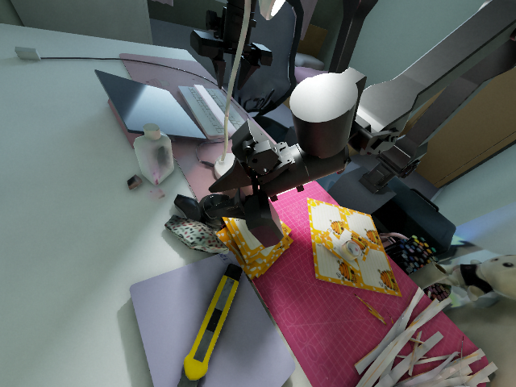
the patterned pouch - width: 4.4 cm
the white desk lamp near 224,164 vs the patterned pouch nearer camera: the patterned pouch
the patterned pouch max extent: 10.8 cm
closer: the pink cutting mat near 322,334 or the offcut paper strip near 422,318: the pink cutting mat
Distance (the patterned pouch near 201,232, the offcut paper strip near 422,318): 42.4 cm
